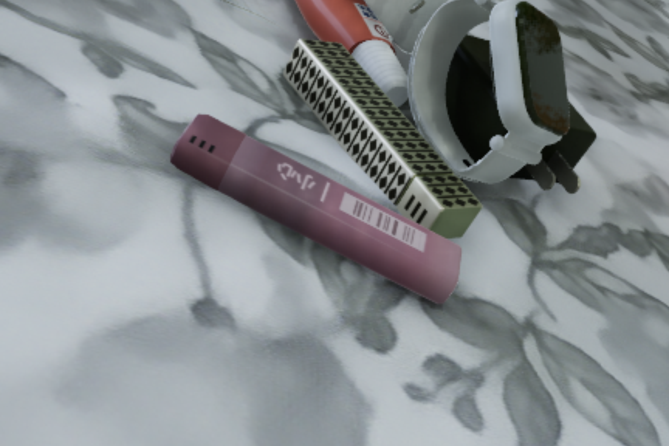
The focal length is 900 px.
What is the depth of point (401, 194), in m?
0.257
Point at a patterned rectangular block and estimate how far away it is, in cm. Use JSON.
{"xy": [421, 192], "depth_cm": 25.1}
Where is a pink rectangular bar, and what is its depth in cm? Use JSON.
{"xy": [352, 225], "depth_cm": 22.7}
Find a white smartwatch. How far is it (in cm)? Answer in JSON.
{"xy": [536, 72], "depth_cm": 26.8}
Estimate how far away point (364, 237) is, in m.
0.228
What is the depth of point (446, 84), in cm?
31.3
